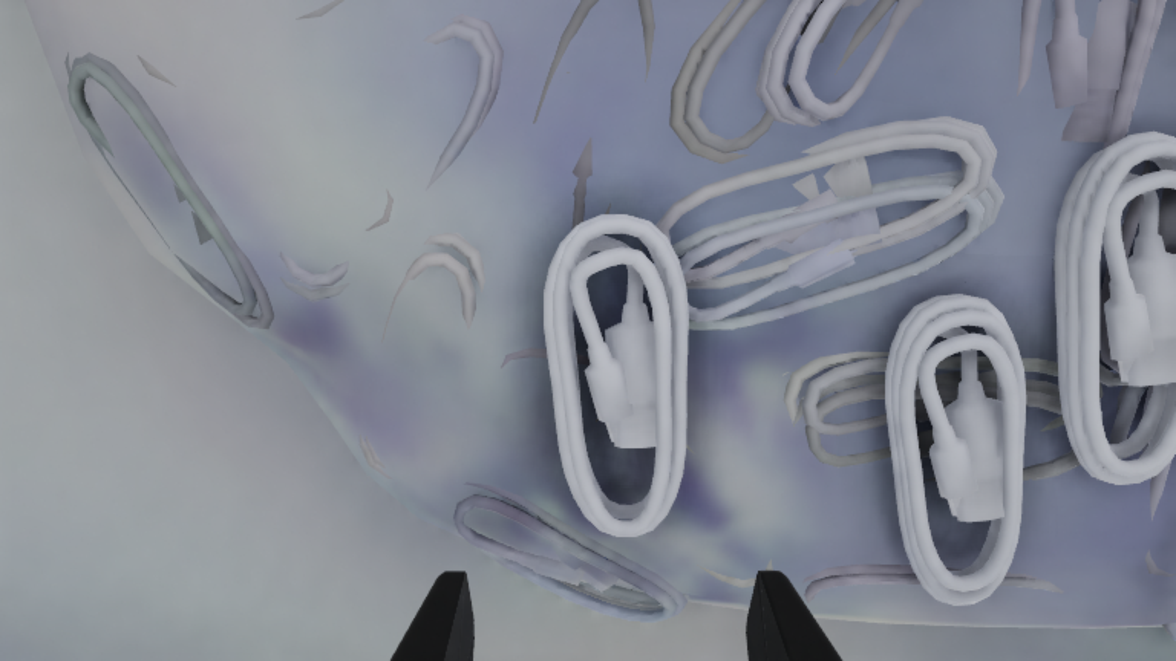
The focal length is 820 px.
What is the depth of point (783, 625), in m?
0.093
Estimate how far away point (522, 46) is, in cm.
16.4
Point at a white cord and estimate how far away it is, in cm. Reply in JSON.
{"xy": [639, 410], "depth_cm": 17.3}
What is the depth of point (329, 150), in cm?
16.9
